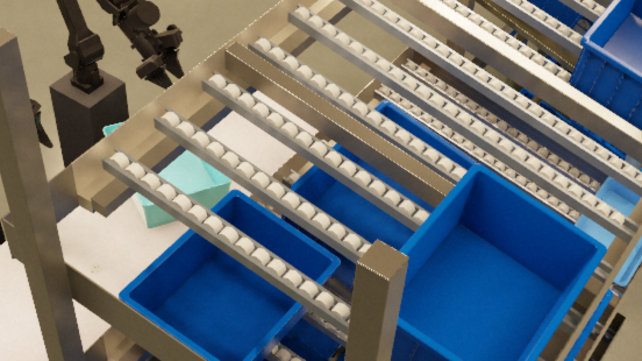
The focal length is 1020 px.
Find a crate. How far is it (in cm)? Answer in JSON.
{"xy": [491, 277], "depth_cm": 191.8}
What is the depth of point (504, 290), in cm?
190.9
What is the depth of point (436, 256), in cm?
190.8
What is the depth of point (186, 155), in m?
2.741
